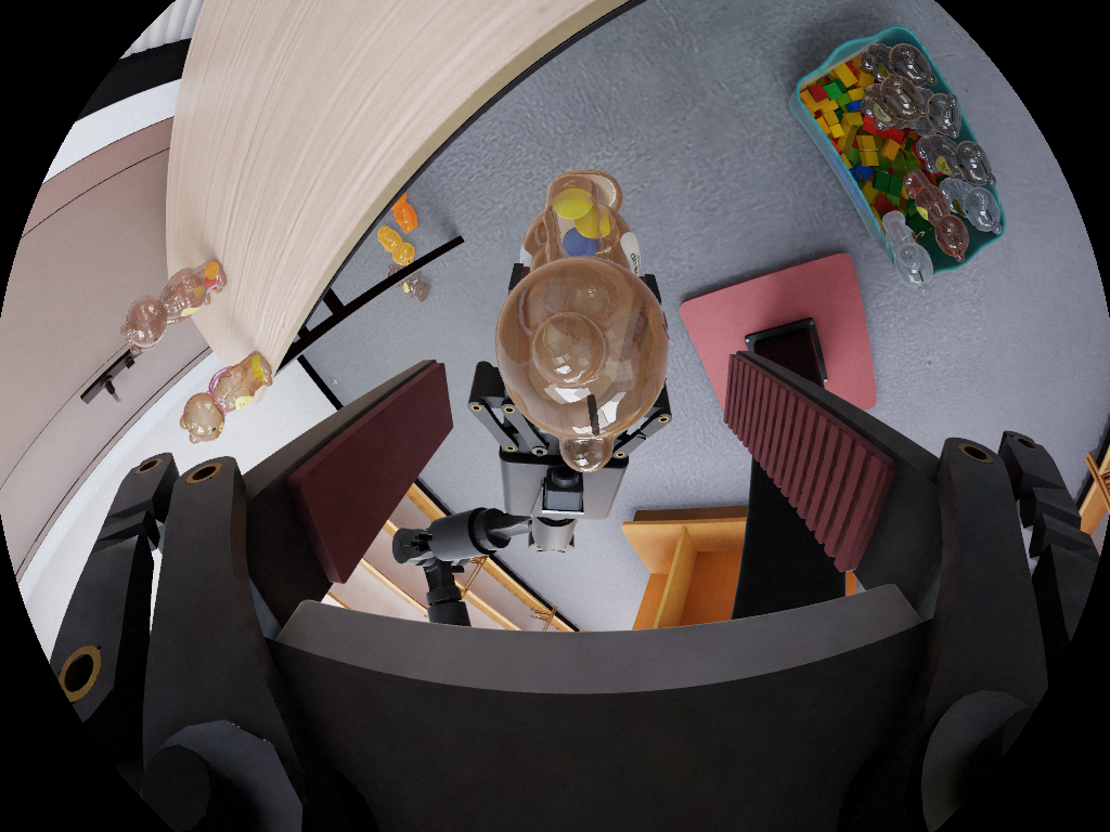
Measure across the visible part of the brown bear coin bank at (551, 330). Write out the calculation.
Actual span ~ 6.3 cm
Endpoints: (495, 350), (654, 295)
Apparent span = sqrt((654 - 495)**2 + (350 - 295)**2) = 168 px
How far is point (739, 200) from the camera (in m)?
0.720
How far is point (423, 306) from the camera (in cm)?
134.1
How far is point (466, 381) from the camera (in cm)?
152.5
